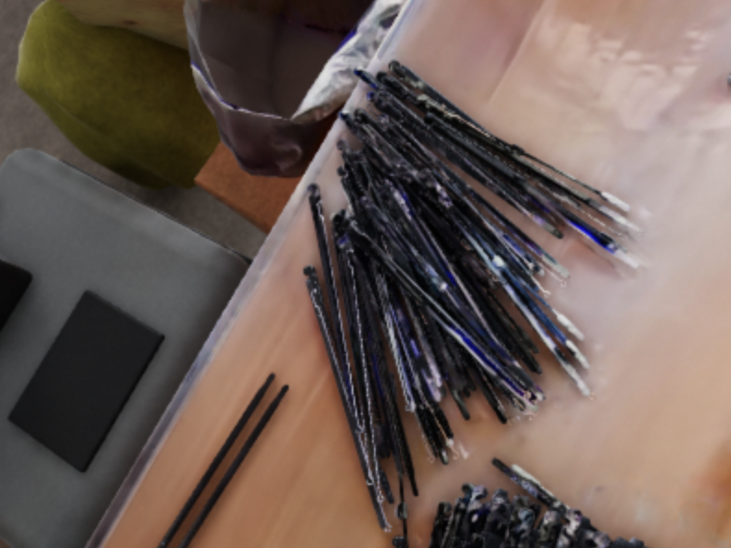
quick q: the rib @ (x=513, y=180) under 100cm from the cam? Yes.
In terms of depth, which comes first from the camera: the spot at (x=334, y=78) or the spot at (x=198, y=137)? The spot at (x=334, y=78).
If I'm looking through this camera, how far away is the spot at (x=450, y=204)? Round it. 59cm.
